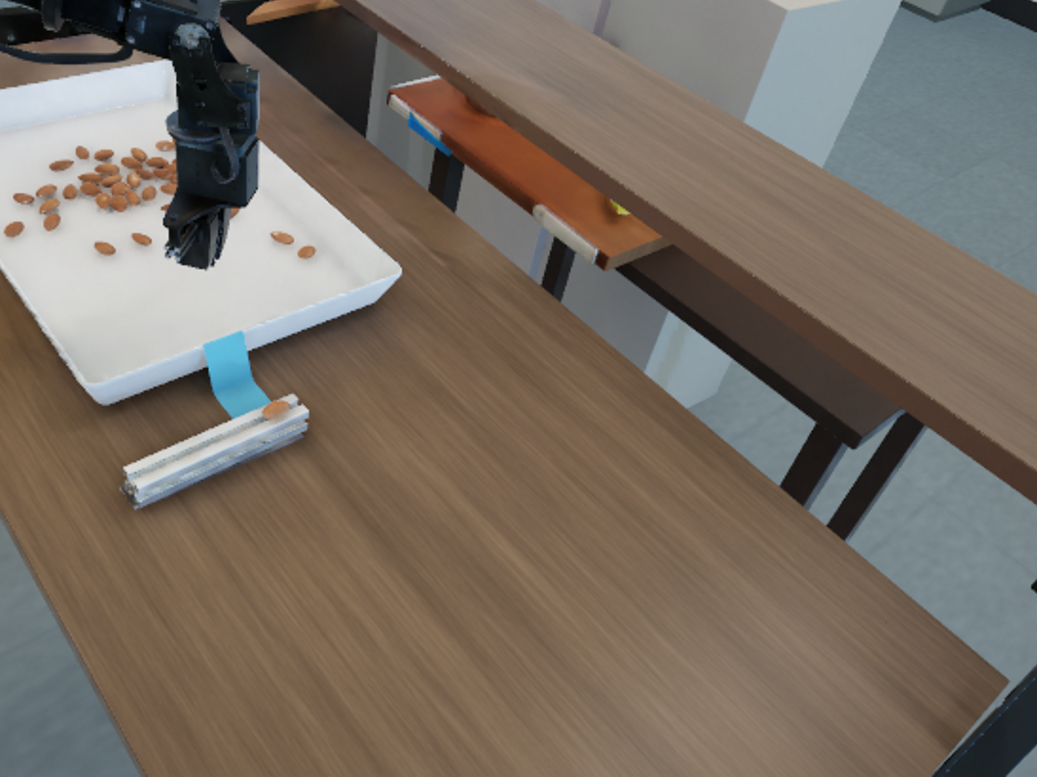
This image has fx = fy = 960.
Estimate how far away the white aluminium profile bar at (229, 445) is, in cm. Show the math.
Physical size ≈ 12.6 cm
Edges: (121, 492), (308, 411)
Size in the image = sqrt((308 - 121)^2 + (492 - 411)^2) = 204 px
Distance = focal length * physical size / size in the image = 960 * 12.6 / 204 = 59.3 cm
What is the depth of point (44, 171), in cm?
82.4
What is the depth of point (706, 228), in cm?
72.4
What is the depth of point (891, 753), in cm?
53.6
